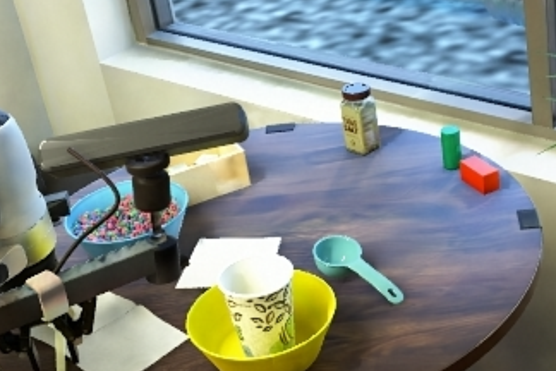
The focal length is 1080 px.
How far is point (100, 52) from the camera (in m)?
2.85
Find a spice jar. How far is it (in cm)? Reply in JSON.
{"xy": [368, 141], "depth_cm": 170.9}
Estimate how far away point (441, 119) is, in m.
2.25
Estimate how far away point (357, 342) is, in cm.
129.0
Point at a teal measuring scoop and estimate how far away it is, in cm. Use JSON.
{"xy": [345, 261], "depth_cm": 143.9}
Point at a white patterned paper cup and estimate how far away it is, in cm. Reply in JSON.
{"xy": [266, 280], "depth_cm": 127.8}
